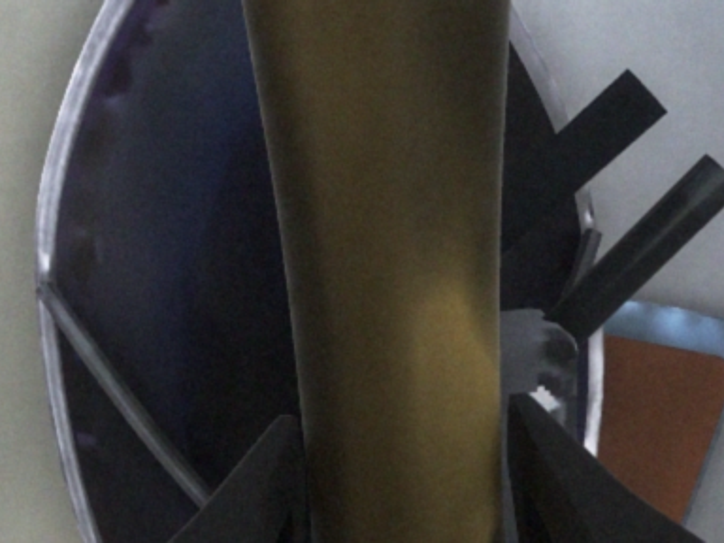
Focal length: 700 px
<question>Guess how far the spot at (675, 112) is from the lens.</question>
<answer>around 233 mm</answer>
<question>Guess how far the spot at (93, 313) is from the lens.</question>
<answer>around 183 mm</answer>
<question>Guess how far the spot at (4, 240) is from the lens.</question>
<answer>around 225 mm</answer>
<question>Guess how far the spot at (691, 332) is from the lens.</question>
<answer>around 248 mm</answer>
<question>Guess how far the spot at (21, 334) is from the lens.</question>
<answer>around 233 mm</answer>
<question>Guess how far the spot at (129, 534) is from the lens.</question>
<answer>around 200 mm</answer>
